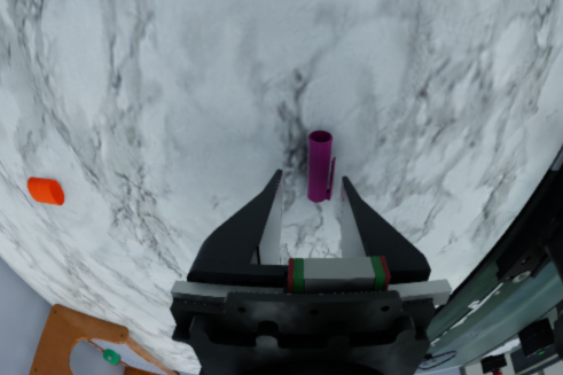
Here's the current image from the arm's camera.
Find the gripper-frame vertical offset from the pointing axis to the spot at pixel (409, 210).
down 3.3 cm
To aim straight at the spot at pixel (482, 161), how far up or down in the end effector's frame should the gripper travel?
up 1.2 cm
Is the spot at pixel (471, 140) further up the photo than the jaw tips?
yes
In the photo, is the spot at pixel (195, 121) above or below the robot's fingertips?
above
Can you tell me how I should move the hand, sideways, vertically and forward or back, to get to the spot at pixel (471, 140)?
right 10.3 cm, up 2.8 cm and forward 0.8 cm
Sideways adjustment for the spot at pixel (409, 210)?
right 7.6 cm
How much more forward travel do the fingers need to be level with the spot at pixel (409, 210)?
2.7 cm
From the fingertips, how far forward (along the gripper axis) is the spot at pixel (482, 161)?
1.3 cm
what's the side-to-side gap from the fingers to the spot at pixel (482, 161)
right 11.9 cm
